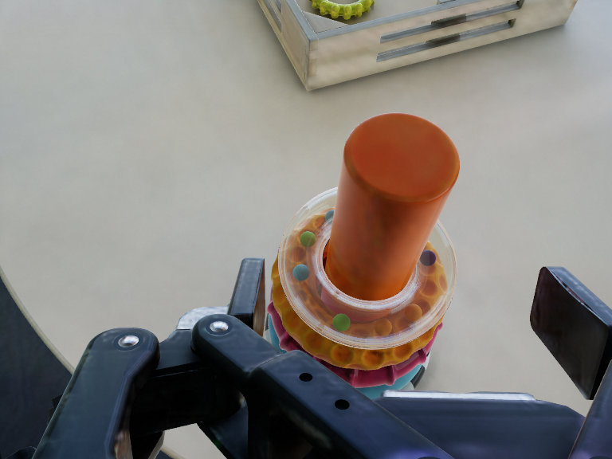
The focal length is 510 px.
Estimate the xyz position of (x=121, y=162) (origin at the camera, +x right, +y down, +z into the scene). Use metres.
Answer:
(-0.147, -0.053, 0.406)

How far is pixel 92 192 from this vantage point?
39.1 centimetres

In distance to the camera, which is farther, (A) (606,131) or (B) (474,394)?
(A) (606,131)

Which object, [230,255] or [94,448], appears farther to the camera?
[230,255]

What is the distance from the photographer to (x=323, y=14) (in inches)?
19.69

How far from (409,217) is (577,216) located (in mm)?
286

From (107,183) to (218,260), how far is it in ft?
0.370

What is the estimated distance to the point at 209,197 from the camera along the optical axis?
1.287 feet

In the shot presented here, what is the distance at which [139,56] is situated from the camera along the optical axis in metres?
0.469

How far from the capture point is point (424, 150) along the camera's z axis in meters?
0.173

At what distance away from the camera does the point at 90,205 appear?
1.263ft

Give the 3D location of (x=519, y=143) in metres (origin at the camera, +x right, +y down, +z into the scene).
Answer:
(0.181, -0.073, 0.431)

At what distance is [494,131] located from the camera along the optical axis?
0.437 metres

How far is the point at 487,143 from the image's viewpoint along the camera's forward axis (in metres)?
0.430

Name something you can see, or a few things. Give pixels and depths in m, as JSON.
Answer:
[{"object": "yellow-green ring", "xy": [335, 7], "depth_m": 0.488}, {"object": "clear ring", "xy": [306, 247], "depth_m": 0.231}, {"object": "orange cylinder", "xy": [380, 218], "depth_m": 0.172}]

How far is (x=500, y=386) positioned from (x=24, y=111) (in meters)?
0.427

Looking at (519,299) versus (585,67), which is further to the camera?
(585,67)

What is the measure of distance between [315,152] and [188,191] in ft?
0.351
